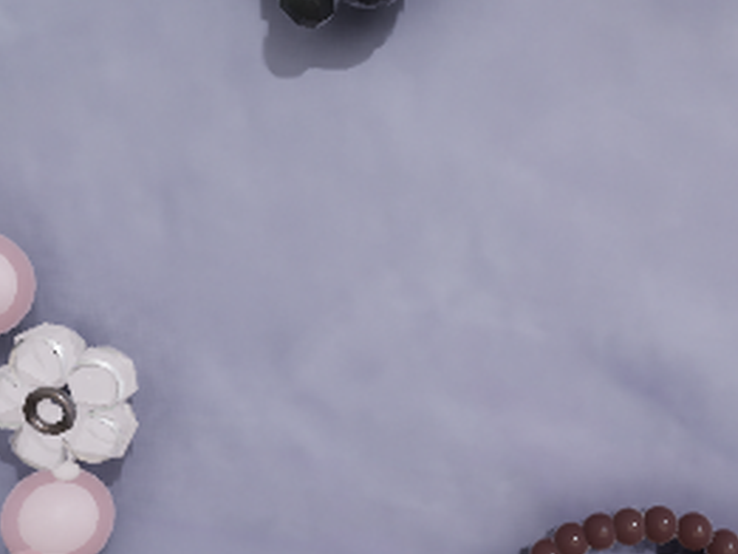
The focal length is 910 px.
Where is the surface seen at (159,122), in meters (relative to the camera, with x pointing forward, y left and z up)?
(0.109, 0.023, 0.017)

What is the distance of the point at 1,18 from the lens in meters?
0.109

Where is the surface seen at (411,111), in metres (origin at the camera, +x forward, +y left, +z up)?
(0.105, -0.005, 0.018)

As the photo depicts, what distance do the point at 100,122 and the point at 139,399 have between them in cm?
3.4

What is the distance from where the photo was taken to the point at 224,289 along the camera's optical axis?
0.114 meters

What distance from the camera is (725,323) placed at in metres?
0.106

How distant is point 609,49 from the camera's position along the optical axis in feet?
0.328

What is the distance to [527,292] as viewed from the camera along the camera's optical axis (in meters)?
0.108

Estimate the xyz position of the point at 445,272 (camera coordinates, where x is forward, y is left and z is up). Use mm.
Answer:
(109, -10, 0)

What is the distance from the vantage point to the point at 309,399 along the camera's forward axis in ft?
0.381

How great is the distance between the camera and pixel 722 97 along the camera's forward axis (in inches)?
3.91

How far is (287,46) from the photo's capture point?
105mm

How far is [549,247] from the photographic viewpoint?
0.349ft
